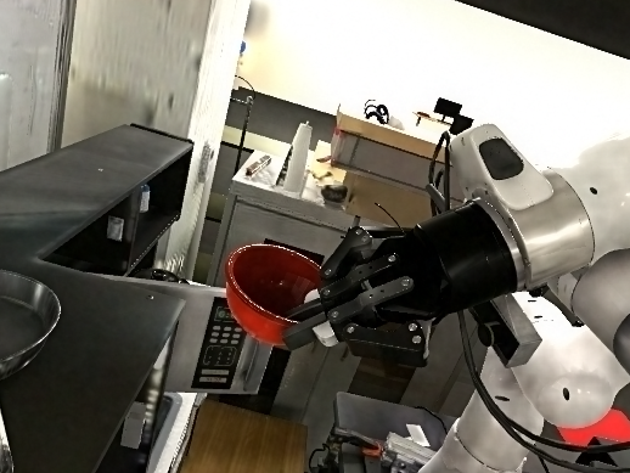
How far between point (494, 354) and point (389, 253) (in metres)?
0.468

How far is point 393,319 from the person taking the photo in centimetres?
34.3

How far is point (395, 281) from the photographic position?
1.118ft

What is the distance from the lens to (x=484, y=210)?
13.18 inches

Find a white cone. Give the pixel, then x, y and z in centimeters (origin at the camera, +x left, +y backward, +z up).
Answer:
(299,155), at (4.5, -138.2, 24.5)

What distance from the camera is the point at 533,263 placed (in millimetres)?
316

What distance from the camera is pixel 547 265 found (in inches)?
12.58

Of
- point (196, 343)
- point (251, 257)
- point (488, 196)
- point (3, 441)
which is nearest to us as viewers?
point (3, 441)

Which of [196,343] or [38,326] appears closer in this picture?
[38,326]

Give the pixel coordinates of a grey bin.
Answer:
(394, 170)

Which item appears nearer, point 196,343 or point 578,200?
point 578,200

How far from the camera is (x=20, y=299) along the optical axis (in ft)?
1.212

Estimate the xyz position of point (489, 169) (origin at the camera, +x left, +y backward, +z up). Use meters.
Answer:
(-0.122, -0.322, 0.047)

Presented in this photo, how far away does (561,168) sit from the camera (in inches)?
12.99

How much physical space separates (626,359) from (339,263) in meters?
0.222

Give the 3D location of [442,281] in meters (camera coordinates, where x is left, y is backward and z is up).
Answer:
(-0.092, -0.333, -0.033)

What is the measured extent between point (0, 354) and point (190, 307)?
20.2cm

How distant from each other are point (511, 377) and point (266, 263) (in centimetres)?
50.1

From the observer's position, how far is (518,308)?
37.6 centimetres
